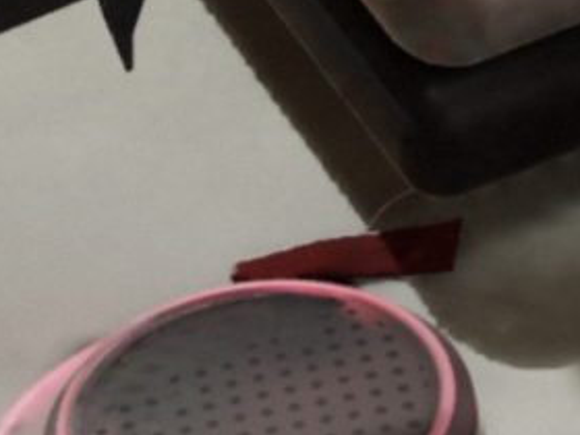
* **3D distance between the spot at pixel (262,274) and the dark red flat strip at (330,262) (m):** 0.03
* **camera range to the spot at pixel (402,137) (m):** 1.65
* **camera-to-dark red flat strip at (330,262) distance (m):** 1.72
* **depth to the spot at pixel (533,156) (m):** 1.67
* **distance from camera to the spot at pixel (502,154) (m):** 1.66
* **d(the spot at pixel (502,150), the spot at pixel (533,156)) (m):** 0.02
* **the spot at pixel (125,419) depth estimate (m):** 1.63
